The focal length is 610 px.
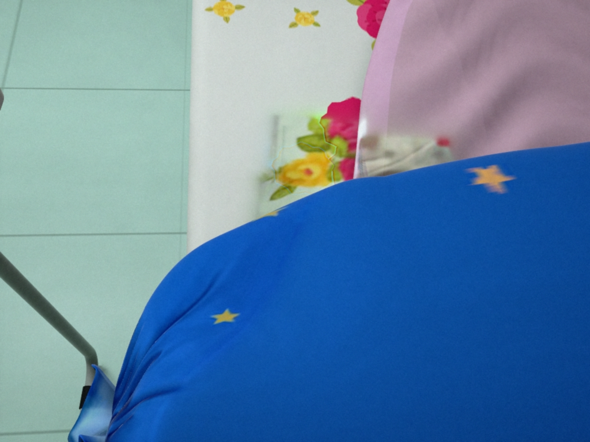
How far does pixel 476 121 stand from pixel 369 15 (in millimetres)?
204

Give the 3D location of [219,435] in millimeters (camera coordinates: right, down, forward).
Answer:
(-39, 110, 313)

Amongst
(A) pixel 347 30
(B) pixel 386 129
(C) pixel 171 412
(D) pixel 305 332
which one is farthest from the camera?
(A) pixel 347 30

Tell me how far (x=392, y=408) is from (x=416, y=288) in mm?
76

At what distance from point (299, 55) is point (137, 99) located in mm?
545

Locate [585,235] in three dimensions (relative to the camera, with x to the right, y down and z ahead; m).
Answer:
(0.185, 0.009, 0.388)

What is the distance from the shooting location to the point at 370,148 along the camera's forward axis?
0.557 metres

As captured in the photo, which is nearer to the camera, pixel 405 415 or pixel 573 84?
pixel 405 415

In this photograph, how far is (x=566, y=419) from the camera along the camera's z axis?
328 millimetres

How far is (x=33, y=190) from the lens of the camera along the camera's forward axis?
0.987 m

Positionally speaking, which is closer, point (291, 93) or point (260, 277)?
point (260, 277)

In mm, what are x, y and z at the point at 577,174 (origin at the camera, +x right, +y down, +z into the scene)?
(197, -32, 425)

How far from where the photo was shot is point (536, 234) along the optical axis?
1.274 ft

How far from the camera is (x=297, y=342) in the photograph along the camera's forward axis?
13.76 inches

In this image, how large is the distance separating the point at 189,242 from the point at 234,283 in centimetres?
15.5

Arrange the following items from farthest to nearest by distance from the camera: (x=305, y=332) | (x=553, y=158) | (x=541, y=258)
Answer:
1. (x=553, y=158)
2. (x=541, y=258)
3. (x=305, y=332)

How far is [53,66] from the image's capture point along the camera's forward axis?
1117 mm

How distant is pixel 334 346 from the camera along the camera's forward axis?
13.62 inches

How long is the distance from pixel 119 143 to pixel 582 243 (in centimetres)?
83.3

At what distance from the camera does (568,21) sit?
627 millimetres

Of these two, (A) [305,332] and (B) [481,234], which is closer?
(A) [305,332]

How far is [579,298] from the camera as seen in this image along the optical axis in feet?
1.186

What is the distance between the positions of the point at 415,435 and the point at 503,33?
0.445 meters
